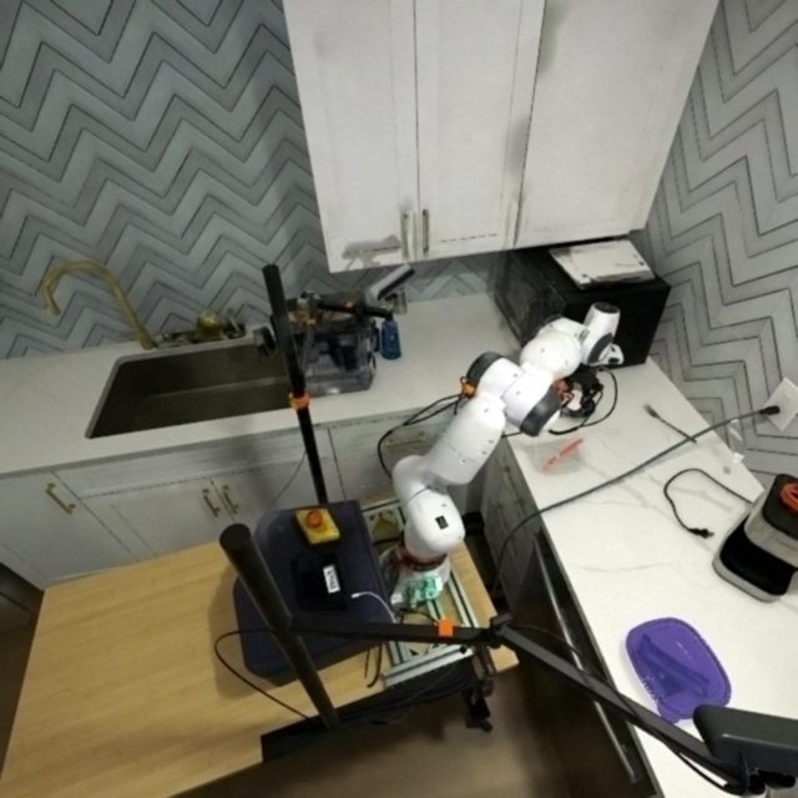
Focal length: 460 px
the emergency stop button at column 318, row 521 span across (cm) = 8.0
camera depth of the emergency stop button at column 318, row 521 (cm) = 117.9
